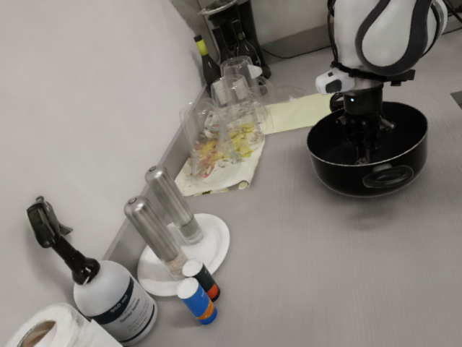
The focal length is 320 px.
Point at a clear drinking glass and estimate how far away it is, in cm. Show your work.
Position in the image: (211, 151)
Opposite edges: (208, 98), (223, 182)
Apparent size = sqrt((223 - 208)**2 + (182 - 98)**2) = 85 px
Actual size ~ 23.2 cm
Distance from the camera = focal length * actual size / apparent size = 320 * 23.2 / 85 = 87.3 cm
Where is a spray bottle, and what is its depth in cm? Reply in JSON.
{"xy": [105, 302], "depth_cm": 54.1}
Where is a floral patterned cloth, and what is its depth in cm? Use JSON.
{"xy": [182, 184], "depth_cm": 96.1}
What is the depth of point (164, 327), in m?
0.613
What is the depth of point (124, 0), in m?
0.914
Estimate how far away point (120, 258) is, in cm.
70.8
